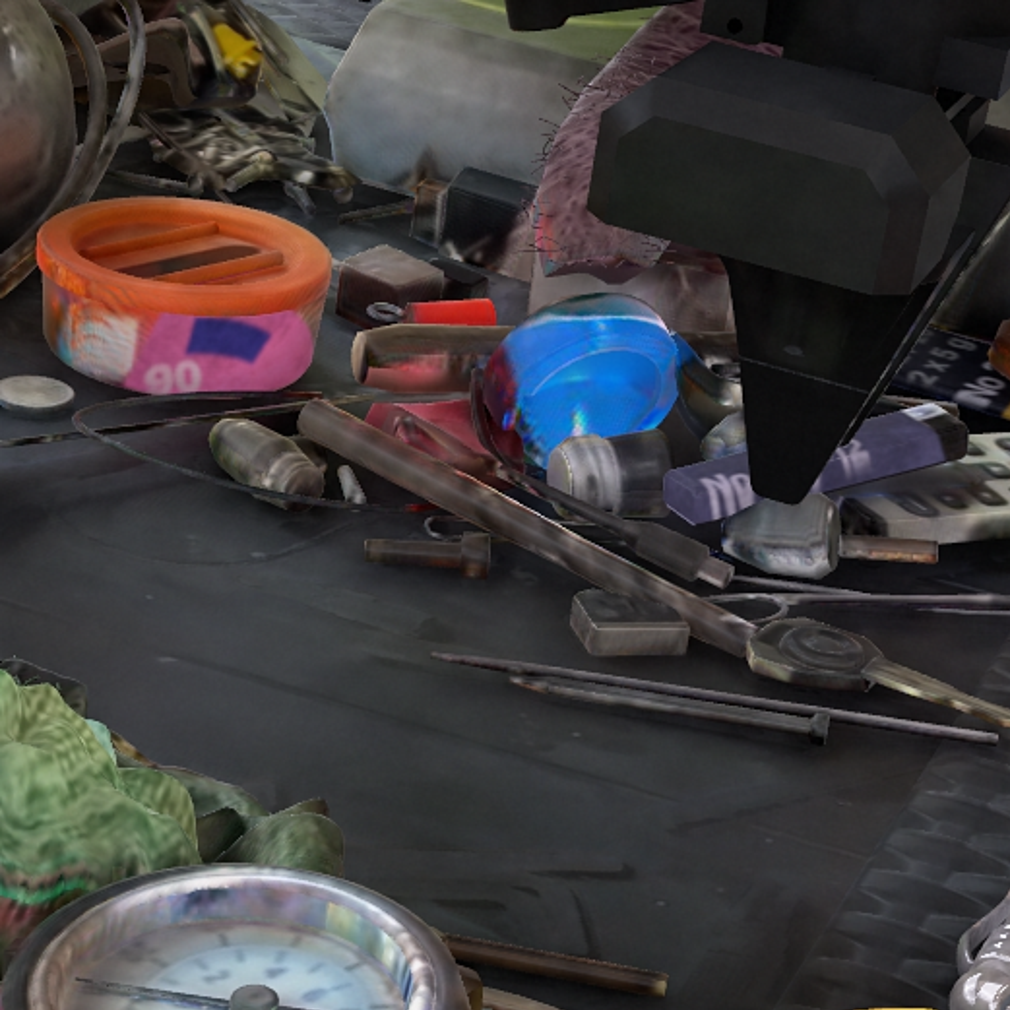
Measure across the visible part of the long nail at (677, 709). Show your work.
True size: about 6.2 cm
Opposite edges: (531, 689), (827, 730)
Apparent size = sqrt((827 - 531)^2 + (730 - 689)^2) = 299 px
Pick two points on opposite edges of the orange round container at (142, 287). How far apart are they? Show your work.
True size: about 6.8 cm
Opposite edges: (42, 296), (325, 296)
Apparent size = 325 - 42 = 283 px
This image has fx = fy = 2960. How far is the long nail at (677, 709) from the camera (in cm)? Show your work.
Distance from the camera = focal length * true size / apparent size = 2960 * 6.2 / 299 = 61.4 cm
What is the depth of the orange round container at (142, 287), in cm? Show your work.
Distance from the camera = focal length * true size / apparent size = 2960 * 6.8 / 283 = 71.1 cm
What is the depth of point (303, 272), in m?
0.730
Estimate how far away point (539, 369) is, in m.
0.694
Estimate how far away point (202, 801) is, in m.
0.491
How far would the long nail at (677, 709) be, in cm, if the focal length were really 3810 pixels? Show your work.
Distance from the camera = focal length * true size / apparent size = 3810 * 6.2 / 299 = 79.0 cm
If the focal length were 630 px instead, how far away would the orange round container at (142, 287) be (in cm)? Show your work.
Distance from the camera = focal length * true size / apparent size = 630 * 6.8 / 283 = 15.1 cm
